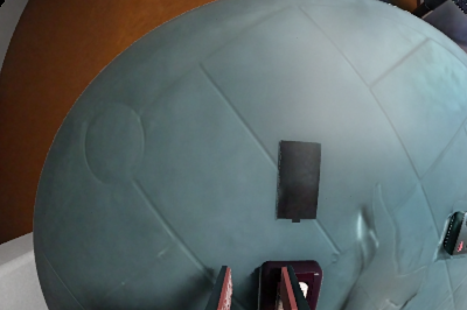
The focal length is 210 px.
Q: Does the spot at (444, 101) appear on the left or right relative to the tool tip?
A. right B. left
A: A
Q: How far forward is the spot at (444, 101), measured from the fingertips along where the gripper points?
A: 2.6 centimeters
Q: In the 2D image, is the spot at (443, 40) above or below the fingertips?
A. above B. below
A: A
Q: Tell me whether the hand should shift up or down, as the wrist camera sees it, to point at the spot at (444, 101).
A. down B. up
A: B
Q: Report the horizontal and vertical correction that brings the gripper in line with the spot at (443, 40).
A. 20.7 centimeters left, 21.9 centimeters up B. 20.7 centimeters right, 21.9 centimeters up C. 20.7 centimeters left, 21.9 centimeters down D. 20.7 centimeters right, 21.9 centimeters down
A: B
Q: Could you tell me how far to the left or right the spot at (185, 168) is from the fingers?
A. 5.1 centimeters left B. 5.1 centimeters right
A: A
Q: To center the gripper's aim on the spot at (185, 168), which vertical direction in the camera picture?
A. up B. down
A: A
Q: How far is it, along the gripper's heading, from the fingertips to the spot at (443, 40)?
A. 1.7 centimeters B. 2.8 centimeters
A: B
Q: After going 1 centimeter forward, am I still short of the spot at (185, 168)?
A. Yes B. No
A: A
